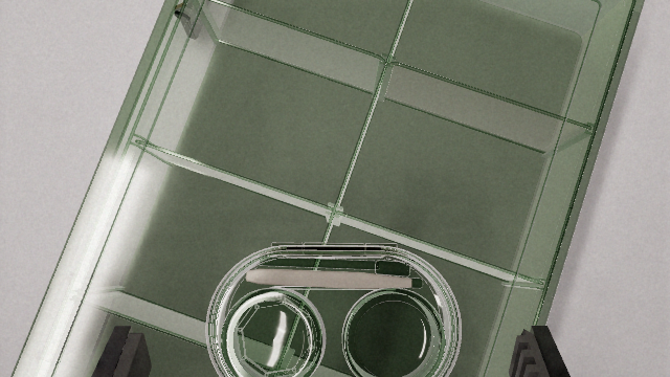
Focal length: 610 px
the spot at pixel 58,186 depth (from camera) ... 21.7 centimetres
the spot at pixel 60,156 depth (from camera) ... 21.9 centimetres
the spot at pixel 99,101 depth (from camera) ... 22.1 centimetres
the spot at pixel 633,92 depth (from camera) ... 22.1 centimetres
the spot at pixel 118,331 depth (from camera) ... 13.4 centimetres
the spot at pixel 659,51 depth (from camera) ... 22.2 centimetres
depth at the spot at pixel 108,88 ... 22.2 centimetres
